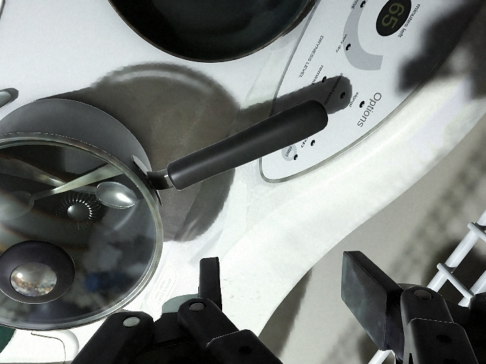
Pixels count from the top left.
The spot at pixel (x=306, y=24) sideways from the fingers: how far (centimeters)?
7.1 centimeters right.
What planar move lines the claw up with the spot at pixel (x=411, y=29), no forward motion (centimeters)?
13.6 centimeters right / 12.0 centimeters up.
How far would the fingers have to move in a straight line to touch the spot at pixel (x=268, y=69) (centimeters)?
29.7 centimeters.
